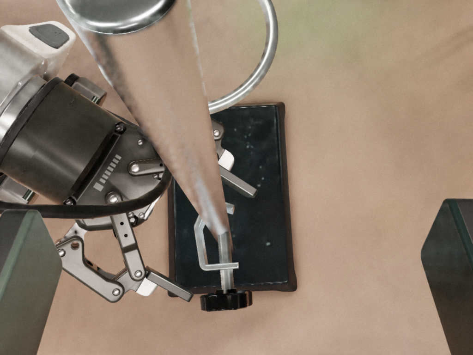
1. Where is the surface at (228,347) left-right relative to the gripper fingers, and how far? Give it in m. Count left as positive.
+0.009
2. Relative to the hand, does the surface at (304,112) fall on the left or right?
right
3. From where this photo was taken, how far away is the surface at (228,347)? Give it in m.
0.497
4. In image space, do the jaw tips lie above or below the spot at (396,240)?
Above.
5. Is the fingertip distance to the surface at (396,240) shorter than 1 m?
Yes.
